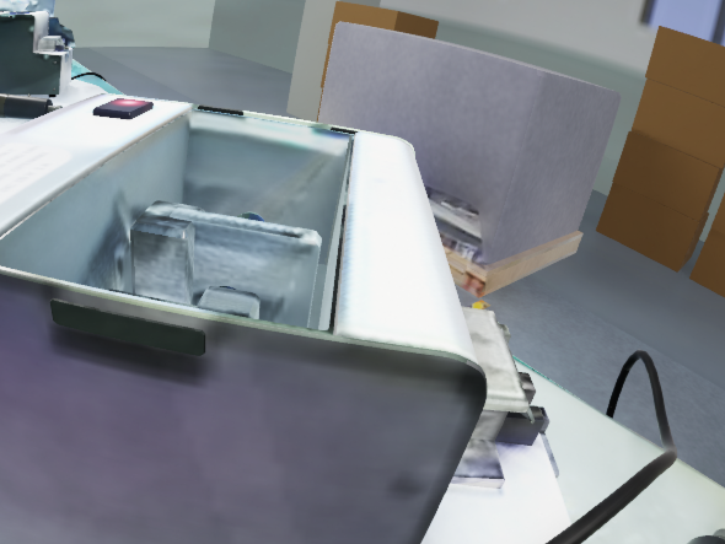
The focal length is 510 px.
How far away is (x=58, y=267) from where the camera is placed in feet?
0.311

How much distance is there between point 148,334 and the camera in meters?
0.066

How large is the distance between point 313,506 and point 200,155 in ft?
0.436

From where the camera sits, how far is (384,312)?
0.244 ft

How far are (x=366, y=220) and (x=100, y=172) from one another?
0.210ft

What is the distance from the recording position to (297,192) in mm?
180

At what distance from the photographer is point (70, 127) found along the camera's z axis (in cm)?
12.7

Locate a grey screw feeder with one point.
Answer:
(109, 345)

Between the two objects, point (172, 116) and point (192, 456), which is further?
point (172, 116)

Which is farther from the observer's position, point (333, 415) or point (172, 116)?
point (172, 116)

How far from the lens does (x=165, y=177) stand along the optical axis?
155 millimetres

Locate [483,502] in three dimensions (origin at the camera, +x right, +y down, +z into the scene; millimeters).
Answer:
(32, 62, 124)

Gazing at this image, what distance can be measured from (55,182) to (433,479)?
0.306ft

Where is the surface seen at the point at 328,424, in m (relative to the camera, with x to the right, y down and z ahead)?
(-0.005, 0.023, 0.073)

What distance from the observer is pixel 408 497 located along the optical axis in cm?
8.2

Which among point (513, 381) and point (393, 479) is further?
point (513, 381)

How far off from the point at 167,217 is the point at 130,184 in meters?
0.019

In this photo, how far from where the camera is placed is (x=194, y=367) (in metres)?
0.069
